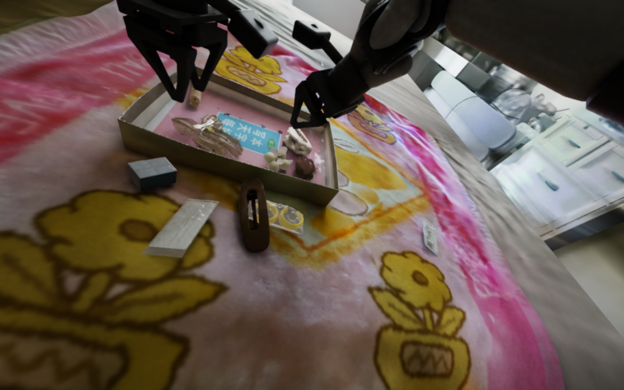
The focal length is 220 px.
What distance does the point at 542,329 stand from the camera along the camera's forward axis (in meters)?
0.431

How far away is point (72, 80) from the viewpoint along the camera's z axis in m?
0.345

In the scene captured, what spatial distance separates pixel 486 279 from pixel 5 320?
0.651 meters

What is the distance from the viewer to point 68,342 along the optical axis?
17.9 cm

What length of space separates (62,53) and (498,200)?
120.0 centimetres

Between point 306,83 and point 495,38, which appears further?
point 306,83

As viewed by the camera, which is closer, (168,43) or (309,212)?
(168,43)

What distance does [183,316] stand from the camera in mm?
211

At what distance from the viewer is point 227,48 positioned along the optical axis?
652 millimetres

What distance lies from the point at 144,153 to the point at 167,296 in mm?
203

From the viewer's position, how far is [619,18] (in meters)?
0.113

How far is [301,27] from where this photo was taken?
0.316 m

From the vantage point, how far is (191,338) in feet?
0.691

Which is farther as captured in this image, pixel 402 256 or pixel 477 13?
pixel 402 256

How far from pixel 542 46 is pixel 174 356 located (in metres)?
0.362

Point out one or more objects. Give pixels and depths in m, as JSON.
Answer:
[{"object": "brown oval hair clip", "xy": [253, 238], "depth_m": 0.270}, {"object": "small blue box", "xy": [161, 172], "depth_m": 0.267}, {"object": "pink fluffy hair clip", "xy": [306, 164], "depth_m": 0.402}]

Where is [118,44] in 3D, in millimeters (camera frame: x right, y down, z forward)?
(-382, -298, 442)

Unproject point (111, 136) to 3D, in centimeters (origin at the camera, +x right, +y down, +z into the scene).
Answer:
(-27.3, -7.9, 30.5)
